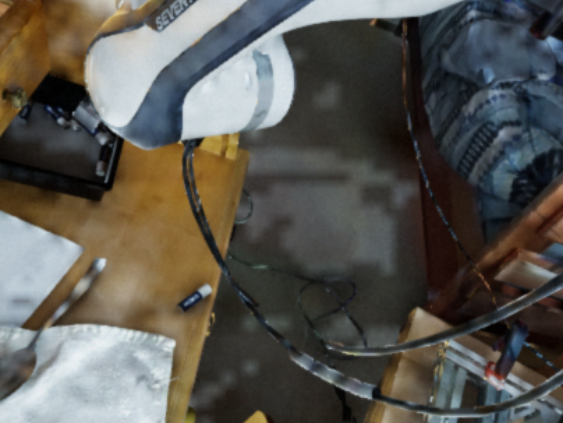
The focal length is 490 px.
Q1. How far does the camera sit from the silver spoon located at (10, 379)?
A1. about 21.1 inches

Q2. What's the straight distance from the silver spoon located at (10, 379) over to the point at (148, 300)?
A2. about 6.5 inches

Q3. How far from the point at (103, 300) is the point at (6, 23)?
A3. about 12.2 inches

